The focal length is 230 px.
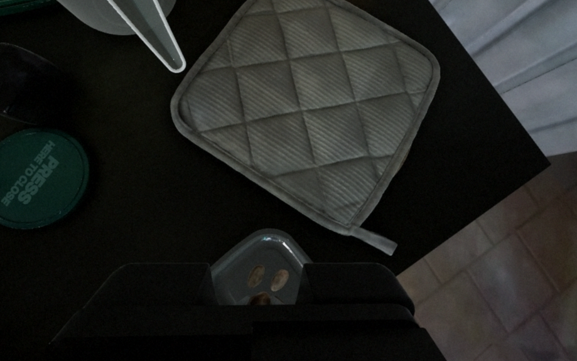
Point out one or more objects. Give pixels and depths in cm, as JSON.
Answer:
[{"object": "grey quilted pot holder", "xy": [340, 98], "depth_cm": 21.2}, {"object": "green disc", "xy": [60, 180], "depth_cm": 18.1}, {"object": "dark rounded block", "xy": [12, 85], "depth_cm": 15.3}]

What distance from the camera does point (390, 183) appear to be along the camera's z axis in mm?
229

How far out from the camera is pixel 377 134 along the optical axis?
211mm

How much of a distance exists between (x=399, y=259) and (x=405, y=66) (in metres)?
0.185

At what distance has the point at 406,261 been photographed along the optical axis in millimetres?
221

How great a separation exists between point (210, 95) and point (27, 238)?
196 millimetres

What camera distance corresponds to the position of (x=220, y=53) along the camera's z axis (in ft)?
0.671

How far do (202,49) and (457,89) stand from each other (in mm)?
275

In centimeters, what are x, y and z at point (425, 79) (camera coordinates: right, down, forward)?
(13.2, -9.9, 22.4)

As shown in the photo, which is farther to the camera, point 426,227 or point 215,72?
point 426,227

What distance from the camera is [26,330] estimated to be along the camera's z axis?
171 mm

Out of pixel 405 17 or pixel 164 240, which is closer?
pixel 164 240

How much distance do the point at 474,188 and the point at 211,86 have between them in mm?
277

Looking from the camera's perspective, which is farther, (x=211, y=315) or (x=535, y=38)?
(x=535, y=38)

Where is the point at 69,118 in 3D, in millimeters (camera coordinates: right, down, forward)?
(-203, -58, 195)

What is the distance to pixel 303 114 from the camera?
0.206m

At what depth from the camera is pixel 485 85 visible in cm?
25.9

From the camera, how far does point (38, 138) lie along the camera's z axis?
0.183 m
